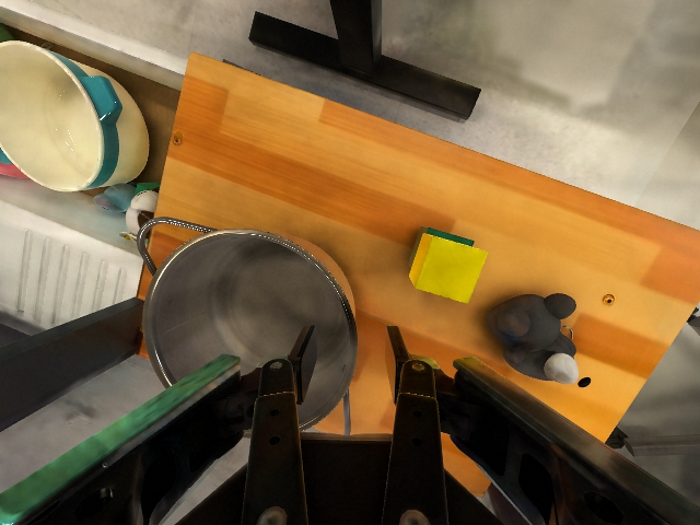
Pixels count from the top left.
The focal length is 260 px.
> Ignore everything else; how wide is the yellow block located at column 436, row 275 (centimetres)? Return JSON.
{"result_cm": 3.5}
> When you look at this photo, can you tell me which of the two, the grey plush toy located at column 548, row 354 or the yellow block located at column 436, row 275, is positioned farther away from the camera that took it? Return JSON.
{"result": "grey plush toy"}
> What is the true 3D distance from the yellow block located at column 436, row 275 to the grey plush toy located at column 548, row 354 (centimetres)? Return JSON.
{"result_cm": 10.2}
